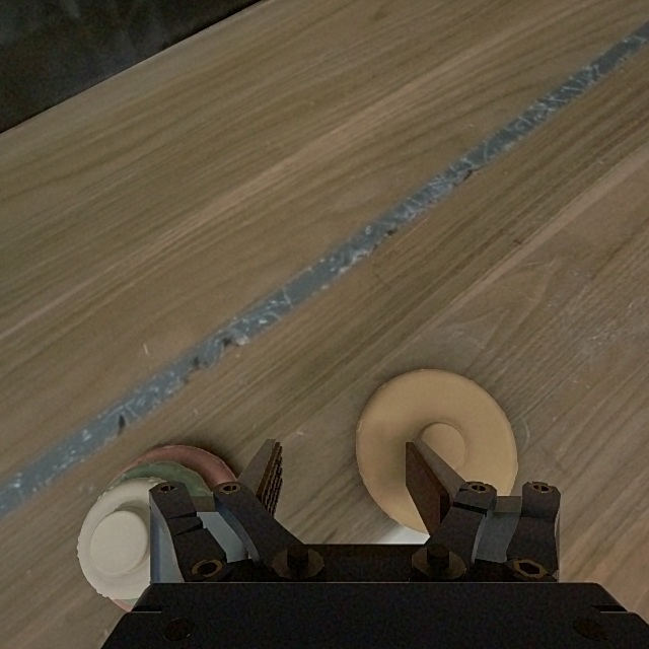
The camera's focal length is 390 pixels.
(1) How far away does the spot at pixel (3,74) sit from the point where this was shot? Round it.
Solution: 12 in
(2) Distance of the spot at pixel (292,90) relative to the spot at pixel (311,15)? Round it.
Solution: 4 in
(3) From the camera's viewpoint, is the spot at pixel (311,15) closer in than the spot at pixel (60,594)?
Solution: no
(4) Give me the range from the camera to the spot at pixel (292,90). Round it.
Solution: 13 in
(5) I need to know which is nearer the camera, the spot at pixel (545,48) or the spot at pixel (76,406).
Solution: the spot at pixel (76,406)
